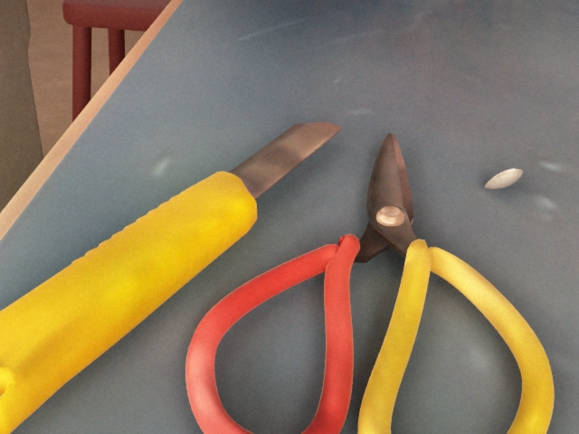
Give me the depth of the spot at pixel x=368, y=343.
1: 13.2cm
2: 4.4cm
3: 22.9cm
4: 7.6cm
3: 22.9cm
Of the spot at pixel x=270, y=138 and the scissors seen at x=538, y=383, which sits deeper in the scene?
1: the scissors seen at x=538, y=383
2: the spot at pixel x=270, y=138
2: the spot at pixel x=270, y=138
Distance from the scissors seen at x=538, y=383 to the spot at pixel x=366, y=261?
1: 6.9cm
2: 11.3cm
1: 6.9cm
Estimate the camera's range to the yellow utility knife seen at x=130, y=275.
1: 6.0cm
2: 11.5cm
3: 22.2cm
3: 22.2cm
